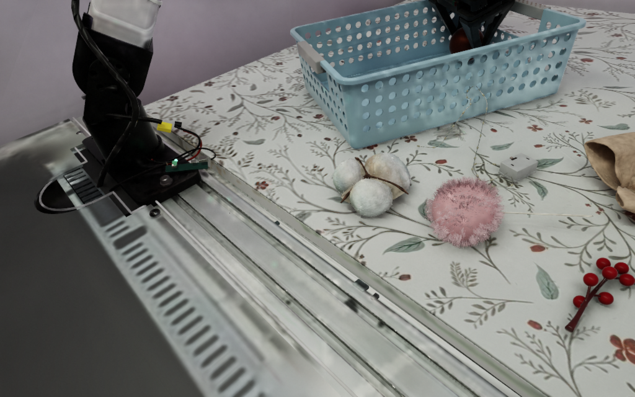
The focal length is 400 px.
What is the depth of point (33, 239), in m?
0.380
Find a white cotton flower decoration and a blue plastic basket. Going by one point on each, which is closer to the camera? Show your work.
White cotton flower decoration: at (368, 193), depth ≈ 33.6 cm
Blue plastic basket: at (394, 111), depth ≈ 42.2 cm
Depths: 33.6 < 42.2
Closer to the camera: white cotton flower decoration
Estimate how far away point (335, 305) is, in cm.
28.6
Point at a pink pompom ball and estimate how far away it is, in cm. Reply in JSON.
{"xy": [470, 215], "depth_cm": 29.2}
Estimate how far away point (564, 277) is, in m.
0.281
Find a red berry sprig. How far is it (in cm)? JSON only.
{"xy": [589, 277], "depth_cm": 25.6}
